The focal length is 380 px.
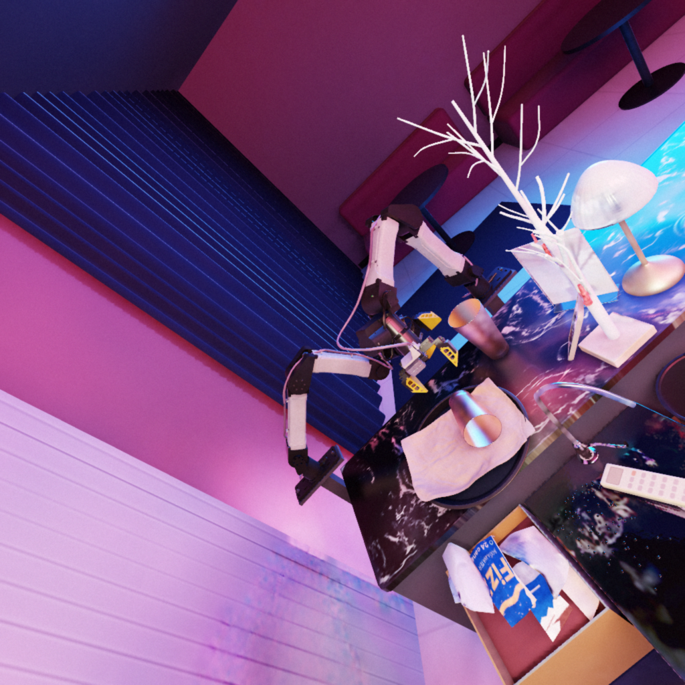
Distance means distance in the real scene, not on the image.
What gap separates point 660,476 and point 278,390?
1.79 m

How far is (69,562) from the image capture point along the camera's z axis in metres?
1.01

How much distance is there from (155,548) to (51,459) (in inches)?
16.01

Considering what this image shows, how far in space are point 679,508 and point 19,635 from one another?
1364 mm

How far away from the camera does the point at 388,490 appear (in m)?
1.02

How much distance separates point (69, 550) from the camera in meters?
1.02

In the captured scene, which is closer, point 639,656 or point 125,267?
point 639,656

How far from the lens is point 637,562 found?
64.0 centimetres

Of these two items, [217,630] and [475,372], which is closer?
[475,372]

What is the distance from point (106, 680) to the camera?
92.3cm

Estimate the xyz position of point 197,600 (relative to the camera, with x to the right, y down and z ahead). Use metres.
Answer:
(-0.446, 0.794, 1.182)

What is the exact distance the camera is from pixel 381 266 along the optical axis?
3.084ft

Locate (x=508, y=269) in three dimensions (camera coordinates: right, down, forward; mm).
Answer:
(513, -225, 1189)

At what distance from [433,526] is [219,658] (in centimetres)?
81.3

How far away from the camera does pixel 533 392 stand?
882 mm

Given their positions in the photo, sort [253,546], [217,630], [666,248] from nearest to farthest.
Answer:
[666,248] → [217,630] → [253,546]

